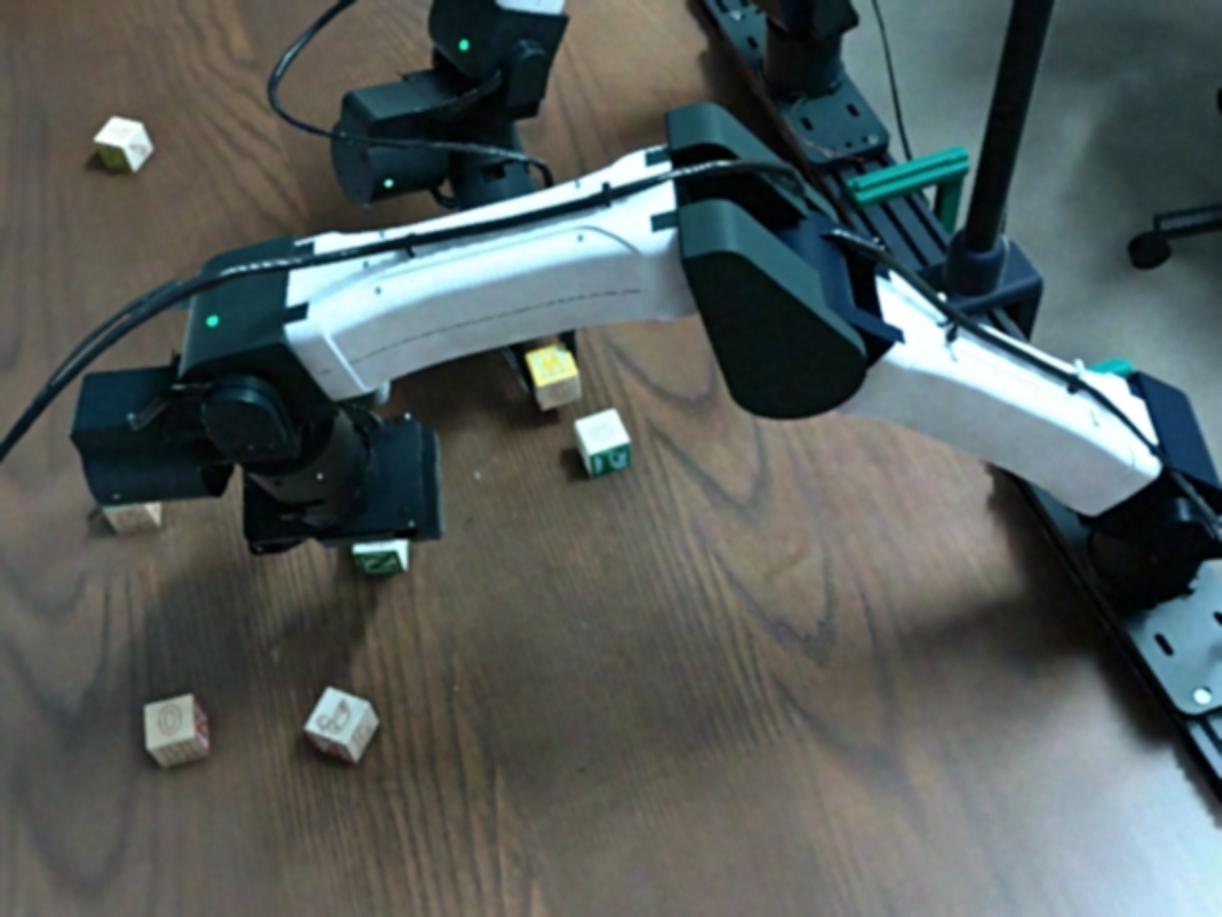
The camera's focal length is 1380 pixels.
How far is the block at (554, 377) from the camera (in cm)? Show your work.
Physical size ≈ 3.9 cm
Edges: (545, 350), (563, 403)
Size in pixels = √((563 − 545)² + (403 − 350)²) = 56 px
Distance from the camera = focal length × physical size / size in pixels = 1380 × 3.9 / 56 = 96.1 cm
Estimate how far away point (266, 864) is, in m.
0.822
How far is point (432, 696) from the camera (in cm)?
87.8
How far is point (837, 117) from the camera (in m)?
1.108
